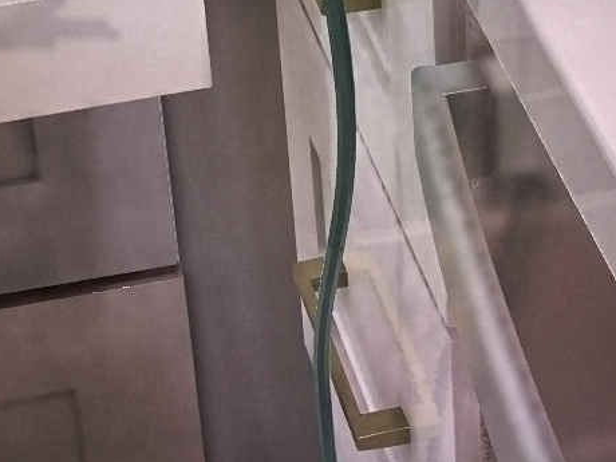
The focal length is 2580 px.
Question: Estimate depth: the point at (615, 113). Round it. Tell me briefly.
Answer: It's 71 cm away.

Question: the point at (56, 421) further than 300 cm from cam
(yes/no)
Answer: no

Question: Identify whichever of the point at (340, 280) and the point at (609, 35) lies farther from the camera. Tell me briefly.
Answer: The more distant is the point at (340, 280).

